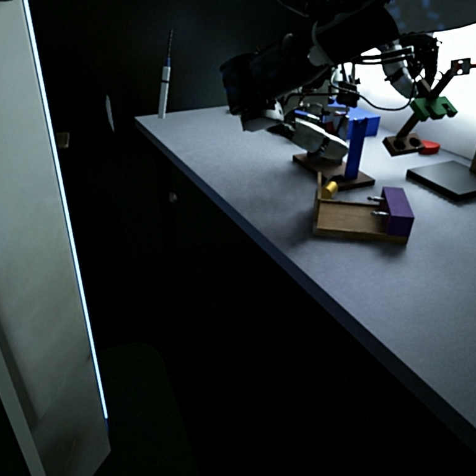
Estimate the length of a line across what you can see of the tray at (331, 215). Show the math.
Real span: about 14.9 cm
Edges: (314, 203), (413, 213)
Apparent span = sqrt((413 - 314)^2 + (213 - 203)^2) = 100 px
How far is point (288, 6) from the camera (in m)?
0.771
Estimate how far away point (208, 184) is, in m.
0.815
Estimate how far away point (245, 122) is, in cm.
50.0
